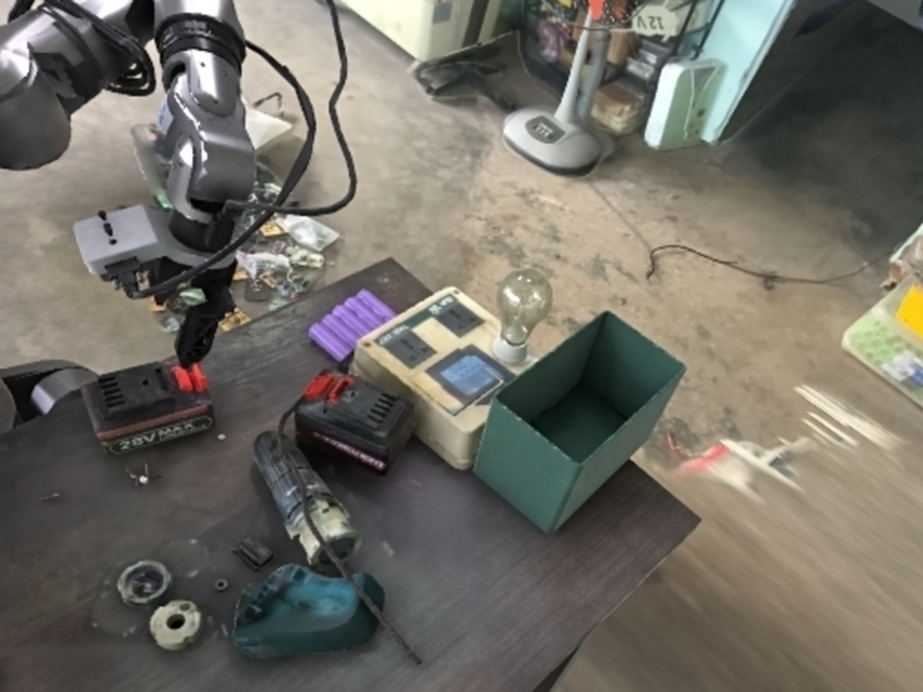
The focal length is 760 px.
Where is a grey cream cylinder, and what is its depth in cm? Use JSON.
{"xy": [269, 471], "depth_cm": 72.4}
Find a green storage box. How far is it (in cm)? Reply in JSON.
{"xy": [553, 447], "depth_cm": 70.0}
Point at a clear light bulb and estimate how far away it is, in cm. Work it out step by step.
Pixel: (516, 291)
Endpoints: (497, 307), (550, 307)
Apparent size = 550 - 497 = 53 px
True size ~ 5.5 cm
Depth = focal length * true size / apparent size = 760 * 5.5 / 53 = 78.9 cm
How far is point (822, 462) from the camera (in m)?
1.993
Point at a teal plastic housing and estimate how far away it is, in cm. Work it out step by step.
Pixel: (278, 611)
Endpoints: (236, 614), (365, 603)
Apparent size = sqrt((365 - 236)**2 + (614 - 603)**2) = 129 px
True size ~ 11.0 cm
Depth = focal length * true size / apparent size = 760 * 11.0 / 129 = 64.8 cm
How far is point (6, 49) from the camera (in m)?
0.547
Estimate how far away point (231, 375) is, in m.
0.827
